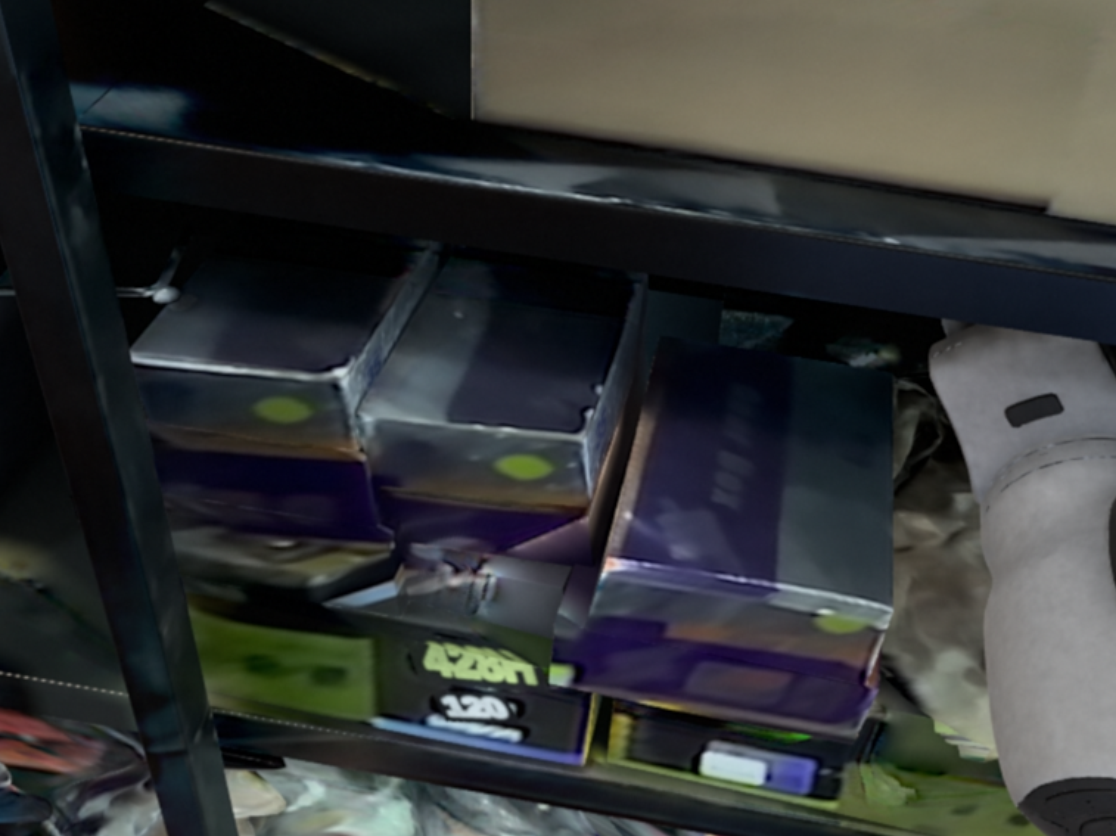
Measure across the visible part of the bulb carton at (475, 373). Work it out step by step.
True size ≈ 10.3 cm
Edges: (387, 360), (626, 397)
Size in pixels = √((626 − 387)² + (397 − 360)²) = 242 px
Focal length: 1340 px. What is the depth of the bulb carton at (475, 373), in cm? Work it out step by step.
Distance = focal length × true size ÷ size in pixels = 1340 × 10.3 ÷ 242 = 57.0 cm
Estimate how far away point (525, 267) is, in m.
0.624
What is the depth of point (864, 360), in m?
0.756
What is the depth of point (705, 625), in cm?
53.3
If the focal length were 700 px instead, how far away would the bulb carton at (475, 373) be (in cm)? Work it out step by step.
Distance = focal length × true size ÷ size in pixels = 700 × 10.3 ÷ 242 = 29.8 cm
